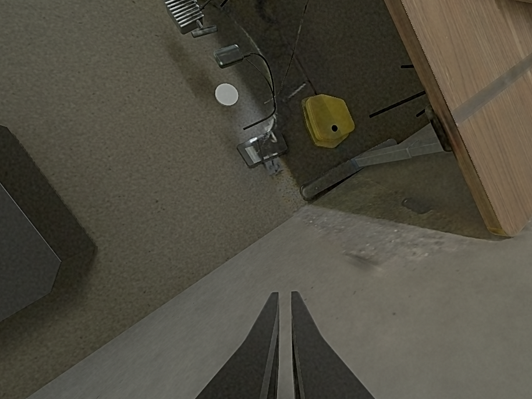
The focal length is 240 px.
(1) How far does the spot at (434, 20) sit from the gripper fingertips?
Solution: 424mm
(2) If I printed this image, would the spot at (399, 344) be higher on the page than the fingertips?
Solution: no
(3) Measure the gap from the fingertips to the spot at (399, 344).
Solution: 317mm
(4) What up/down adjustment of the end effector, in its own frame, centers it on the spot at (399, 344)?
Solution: down 233mm
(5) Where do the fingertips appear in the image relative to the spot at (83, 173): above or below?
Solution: below
